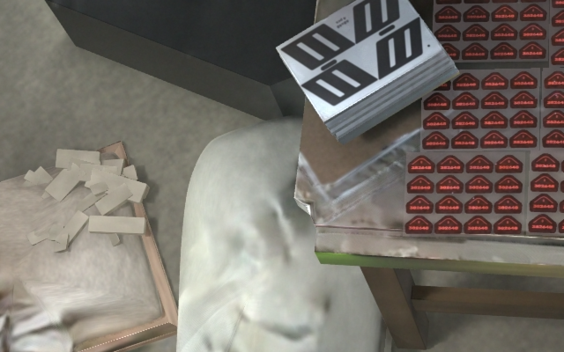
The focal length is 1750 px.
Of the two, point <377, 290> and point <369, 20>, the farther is point <377, 290>.
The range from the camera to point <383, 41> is 2.37 m.
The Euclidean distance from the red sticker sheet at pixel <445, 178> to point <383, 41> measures 0.20 m.
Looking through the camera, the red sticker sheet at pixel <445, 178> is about 2.39 m away.
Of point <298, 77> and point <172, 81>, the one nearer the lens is point <298, 77>.
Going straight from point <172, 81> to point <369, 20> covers 1.05 m.
